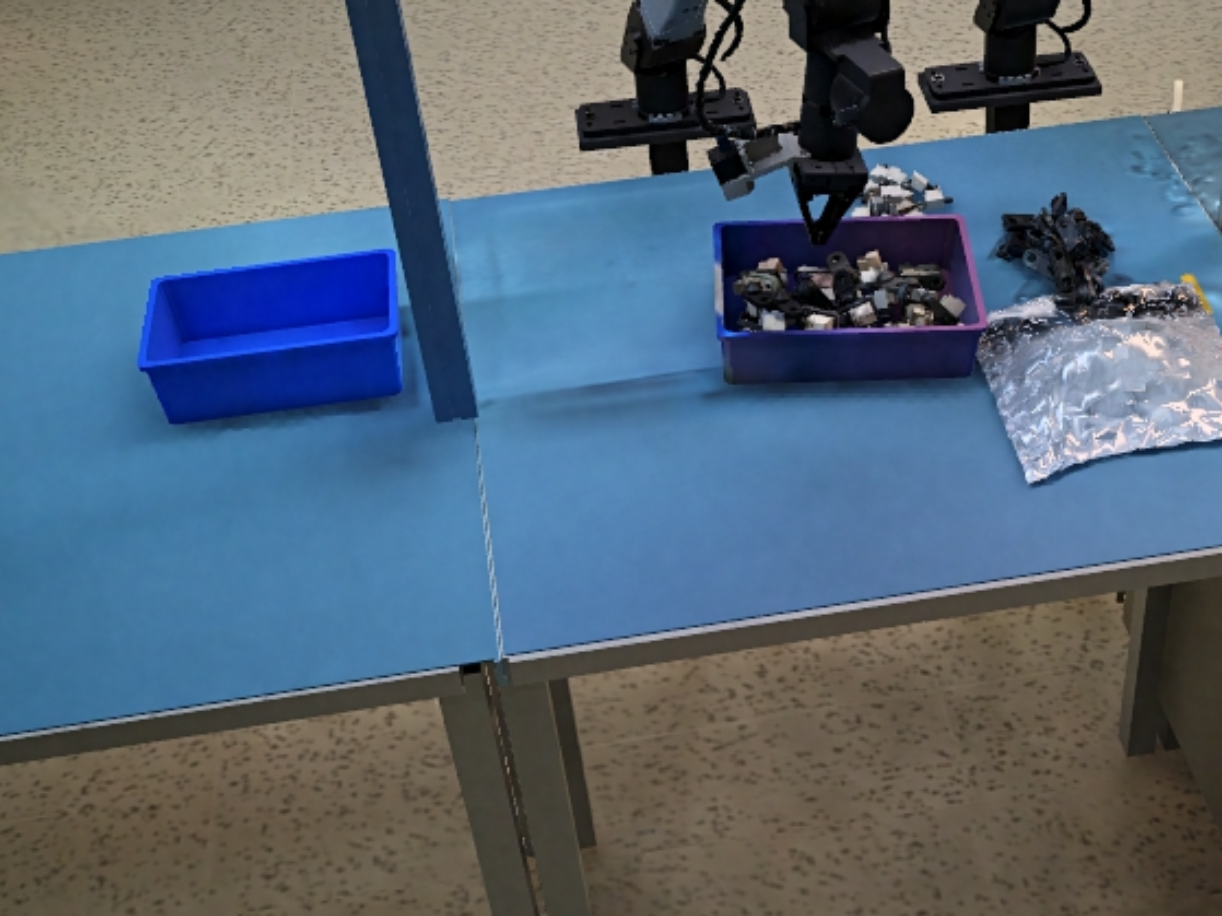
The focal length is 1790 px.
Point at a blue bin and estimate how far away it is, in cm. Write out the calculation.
Location: (335, 311)
Edges: (138, 354), (399, 321)
Size in the image = √((399 − 138)² + (354 − 321)²) = 263 px
True size ≈ 24.3 cm
Distance from the camera = focal length × true size / size in the image = 1790 × 24.3 / 263 = 165.4 cm
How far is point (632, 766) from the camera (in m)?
2.430
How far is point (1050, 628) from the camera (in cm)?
260.3
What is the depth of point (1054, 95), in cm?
214.9
